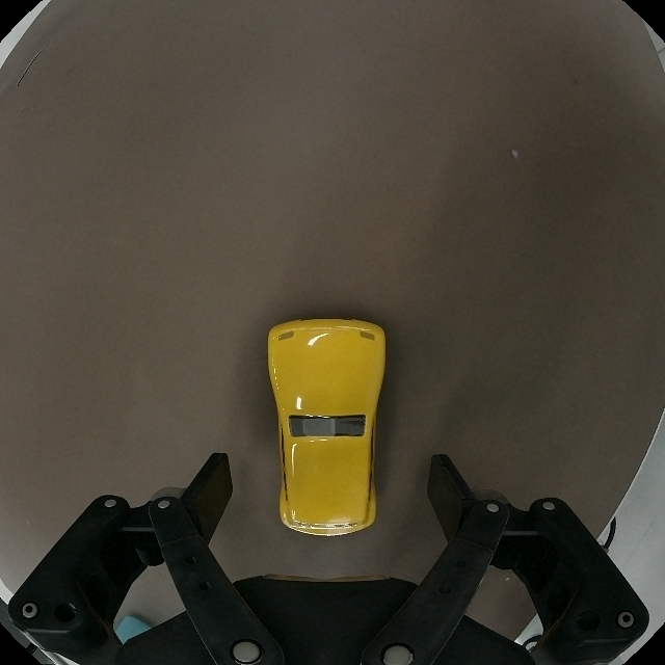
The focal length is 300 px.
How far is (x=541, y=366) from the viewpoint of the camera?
141 millimetres

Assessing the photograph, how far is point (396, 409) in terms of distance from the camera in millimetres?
141

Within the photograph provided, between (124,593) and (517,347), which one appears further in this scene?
(517,347)

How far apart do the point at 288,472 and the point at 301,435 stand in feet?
0.053

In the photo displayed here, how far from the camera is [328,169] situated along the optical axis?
127 millimetres

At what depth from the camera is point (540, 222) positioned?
5.18 inches

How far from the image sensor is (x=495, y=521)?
66 millimetres

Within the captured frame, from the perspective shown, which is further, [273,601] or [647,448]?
[647,448]

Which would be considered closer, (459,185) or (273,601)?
(273,601)

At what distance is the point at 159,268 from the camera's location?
0.130 metres

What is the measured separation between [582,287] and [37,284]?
337 millimetres

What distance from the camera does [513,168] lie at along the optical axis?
0.420 feet

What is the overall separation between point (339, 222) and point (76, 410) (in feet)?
0.624

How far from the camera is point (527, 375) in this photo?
0.463ft

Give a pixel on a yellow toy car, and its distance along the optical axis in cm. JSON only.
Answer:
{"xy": [316, 380], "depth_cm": 11.2}

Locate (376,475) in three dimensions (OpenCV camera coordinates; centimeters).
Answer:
(2.3, 7.4, 14.5)

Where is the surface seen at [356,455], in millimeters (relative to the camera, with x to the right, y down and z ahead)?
(9, 45, 105)

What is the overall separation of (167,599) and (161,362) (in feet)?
0.664
